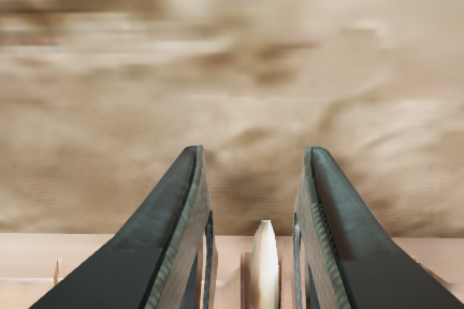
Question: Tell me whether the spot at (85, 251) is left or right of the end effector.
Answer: I'd say left.

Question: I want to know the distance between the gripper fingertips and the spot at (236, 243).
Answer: approx 0.033 m

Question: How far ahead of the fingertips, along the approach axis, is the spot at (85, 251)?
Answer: Around 0.007 m to go.

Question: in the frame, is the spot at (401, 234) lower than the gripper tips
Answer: Yes.

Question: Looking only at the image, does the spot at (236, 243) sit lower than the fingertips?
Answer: Yes.

